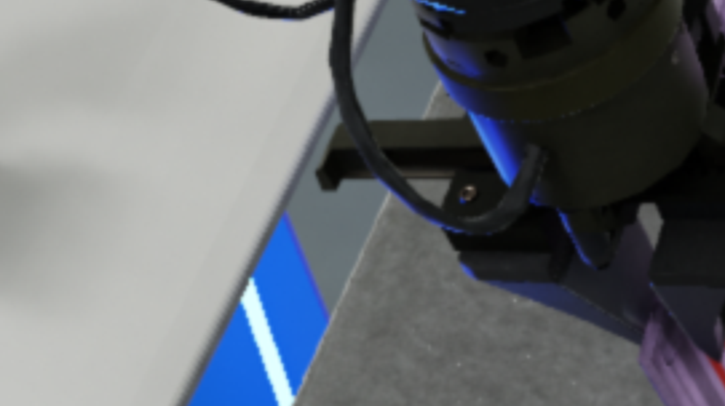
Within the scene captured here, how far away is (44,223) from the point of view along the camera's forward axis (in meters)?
0.679

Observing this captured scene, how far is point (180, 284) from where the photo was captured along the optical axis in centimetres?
64.4

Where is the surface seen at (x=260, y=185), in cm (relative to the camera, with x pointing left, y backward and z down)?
(4.2, -67.0, -0.7)

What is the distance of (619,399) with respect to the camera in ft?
1.865

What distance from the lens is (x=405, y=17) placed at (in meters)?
1.802

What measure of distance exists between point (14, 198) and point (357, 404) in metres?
0.189

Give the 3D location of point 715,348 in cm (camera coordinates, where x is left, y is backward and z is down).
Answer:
(-9.9, -44.6, 4.1)

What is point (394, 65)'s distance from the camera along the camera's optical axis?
1.759m

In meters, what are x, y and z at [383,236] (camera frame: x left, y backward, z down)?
(-0.009, -0.639, 0.013)

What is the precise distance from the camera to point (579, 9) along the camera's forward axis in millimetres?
351

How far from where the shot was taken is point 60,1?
0.763 meters

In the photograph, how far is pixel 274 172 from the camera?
674mm

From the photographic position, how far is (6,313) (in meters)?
0.652

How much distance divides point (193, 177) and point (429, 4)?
339mm

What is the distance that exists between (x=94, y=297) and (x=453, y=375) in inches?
6.02
